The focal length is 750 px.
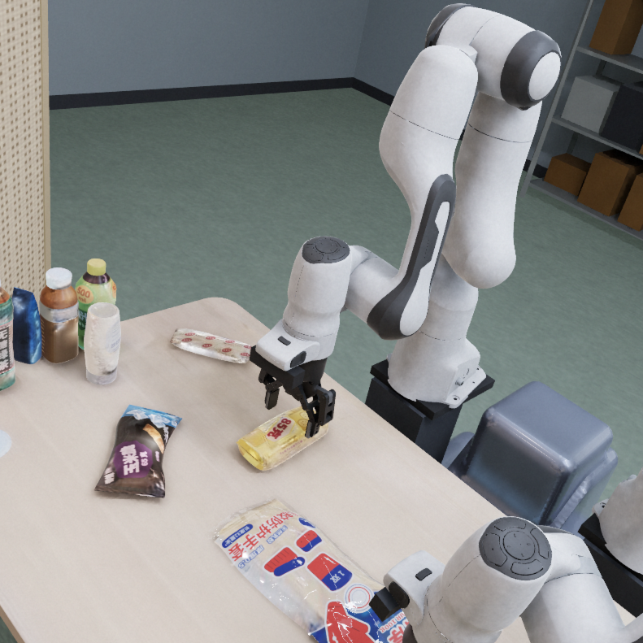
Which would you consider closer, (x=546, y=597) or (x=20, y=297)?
(x=546, y=597)

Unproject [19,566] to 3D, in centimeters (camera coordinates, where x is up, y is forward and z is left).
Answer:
(-32.2, 100.3, 39.5)

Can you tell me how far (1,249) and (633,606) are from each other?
4.850 feet

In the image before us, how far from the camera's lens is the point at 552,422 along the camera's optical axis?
1.43 metres

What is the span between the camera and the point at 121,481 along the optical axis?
1.13 meters

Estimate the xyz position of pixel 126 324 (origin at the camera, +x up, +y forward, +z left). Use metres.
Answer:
(-0.007, 1.496, 0.383)

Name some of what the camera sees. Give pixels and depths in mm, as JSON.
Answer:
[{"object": "dark purple snack pack", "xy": [130, 475], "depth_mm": 1136}]

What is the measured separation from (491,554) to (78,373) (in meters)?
0.88

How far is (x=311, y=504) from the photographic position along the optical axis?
3.877ft

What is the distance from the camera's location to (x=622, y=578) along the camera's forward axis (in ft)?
3.88

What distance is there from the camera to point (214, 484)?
1.18 metres

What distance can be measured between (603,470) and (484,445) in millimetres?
254

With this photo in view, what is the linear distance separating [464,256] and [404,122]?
273 mm

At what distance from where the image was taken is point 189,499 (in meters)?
1.15

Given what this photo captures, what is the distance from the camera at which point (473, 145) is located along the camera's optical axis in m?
1.20

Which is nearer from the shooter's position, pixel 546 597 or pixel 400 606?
pixel 546 597

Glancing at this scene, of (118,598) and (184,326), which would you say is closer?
(118,598)

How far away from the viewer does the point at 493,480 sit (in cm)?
145.8
